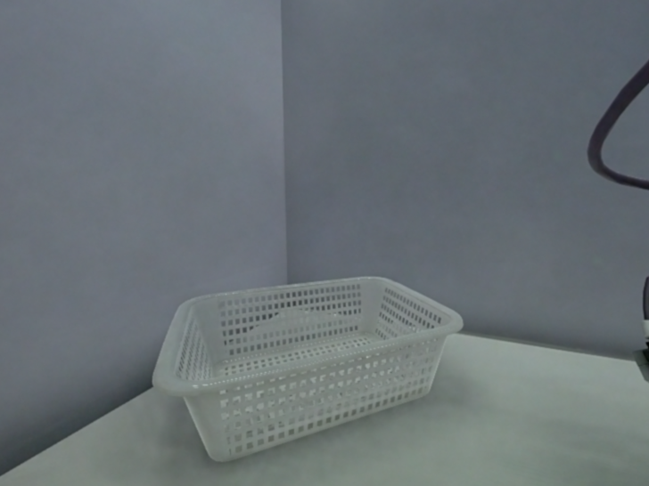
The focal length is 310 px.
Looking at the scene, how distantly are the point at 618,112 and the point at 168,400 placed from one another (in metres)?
0.528

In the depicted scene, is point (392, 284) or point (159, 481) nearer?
point (159, 481)

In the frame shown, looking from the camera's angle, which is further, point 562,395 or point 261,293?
point 261,293

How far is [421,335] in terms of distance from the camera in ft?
1.132

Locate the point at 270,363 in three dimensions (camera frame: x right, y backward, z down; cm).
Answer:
(-7.5, -51.5, 19.2)

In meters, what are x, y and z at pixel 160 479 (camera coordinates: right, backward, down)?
(-0.147, -0.325, 0.222)

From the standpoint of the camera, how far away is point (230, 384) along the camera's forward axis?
286 millimetres

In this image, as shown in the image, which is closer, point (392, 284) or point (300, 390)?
point (300, 390)

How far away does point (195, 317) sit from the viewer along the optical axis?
49.2cm

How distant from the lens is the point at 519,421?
34.3 cm

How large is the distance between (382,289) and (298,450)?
30.6 centimetres

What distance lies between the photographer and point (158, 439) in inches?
14.84

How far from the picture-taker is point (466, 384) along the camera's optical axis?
1.371ft

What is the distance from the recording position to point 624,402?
1.156 feet

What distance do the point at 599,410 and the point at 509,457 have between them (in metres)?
0.162

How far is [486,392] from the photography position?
1.304 ft

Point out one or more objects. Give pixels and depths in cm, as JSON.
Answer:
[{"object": "white plastic basket", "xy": [208, 417], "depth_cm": 30.8}]

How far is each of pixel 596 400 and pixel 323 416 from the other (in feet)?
1.185
